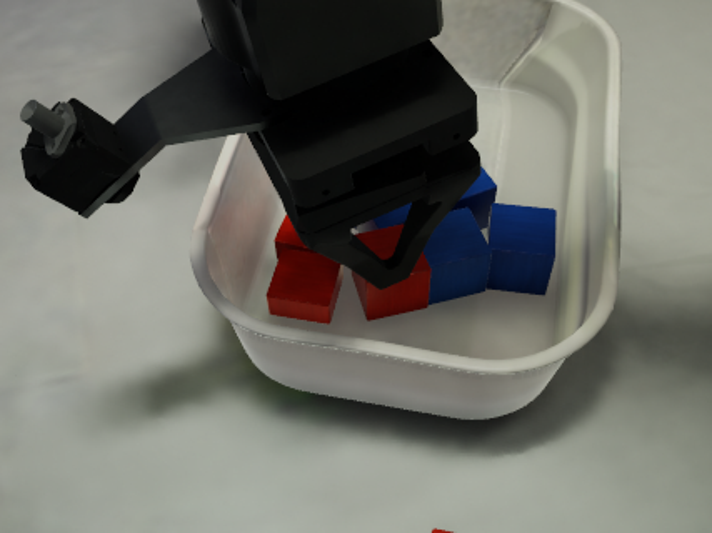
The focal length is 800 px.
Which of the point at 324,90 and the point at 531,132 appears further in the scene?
the point at 531,132

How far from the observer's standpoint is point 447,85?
0.25 m

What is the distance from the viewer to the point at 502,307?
0.40 meters

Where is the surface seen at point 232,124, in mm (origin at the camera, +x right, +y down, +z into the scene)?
(-39, -46, 255)

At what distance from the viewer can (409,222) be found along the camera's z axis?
1.015ft

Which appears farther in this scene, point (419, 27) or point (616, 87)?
point (616, 87)

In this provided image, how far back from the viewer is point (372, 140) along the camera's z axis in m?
0.24

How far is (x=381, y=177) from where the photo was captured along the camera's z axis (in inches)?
10.46

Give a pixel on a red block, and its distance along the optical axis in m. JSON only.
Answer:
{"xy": [307, 278], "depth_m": 0.392}

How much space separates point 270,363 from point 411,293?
77 mm

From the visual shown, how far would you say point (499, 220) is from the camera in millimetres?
392

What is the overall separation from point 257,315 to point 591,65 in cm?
23.1

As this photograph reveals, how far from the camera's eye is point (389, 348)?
31.0 cm

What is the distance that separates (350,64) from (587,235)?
182mm

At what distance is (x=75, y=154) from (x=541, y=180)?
0.28 meters

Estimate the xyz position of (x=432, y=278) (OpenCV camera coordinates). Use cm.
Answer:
(3.6, 0.6, 38.2)

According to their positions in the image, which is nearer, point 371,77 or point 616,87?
point 371,77

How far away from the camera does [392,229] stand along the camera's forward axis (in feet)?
1.28
